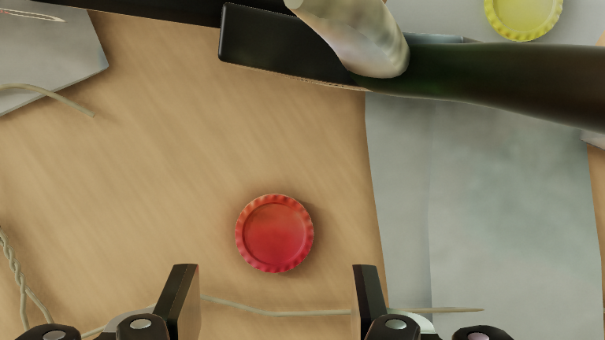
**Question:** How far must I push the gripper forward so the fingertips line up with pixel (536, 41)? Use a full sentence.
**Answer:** Only counting the approach direction, pixel (536, 41) is forward of the fingertip plane by 8.6 centimetres.

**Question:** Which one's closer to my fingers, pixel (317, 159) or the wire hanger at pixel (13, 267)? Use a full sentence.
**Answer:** The jaws are nearer to one of pixel (317, 159) and the wire hanger at pixel (13, 267), namely pixel (317, 159).

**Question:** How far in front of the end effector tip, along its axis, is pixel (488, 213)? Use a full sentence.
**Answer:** The along-axis distance from the fingertips to pixel (488, 213) works out to 6.8 centimetres.

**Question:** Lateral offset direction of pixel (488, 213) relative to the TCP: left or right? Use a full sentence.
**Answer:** The side of the gripper that pixel (488, 213) is on is the right.

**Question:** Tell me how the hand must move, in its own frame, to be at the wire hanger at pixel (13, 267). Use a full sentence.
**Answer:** The gripper should go 10.9 centimetres left, 1.7 centimetres down and 5.7 centimetres forward.

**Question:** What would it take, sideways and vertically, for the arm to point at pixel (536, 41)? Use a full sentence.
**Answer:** Aiming the tool tip at pixel (536, 41) without moving forward requires 10.4 centimetres right and 7.1 centimetres up.

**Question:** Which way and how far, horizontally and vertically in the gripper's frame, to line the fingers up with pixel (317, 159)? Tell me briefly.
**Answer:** Move the gripper 1.4 centimetres right and 2.3 centimetres up.

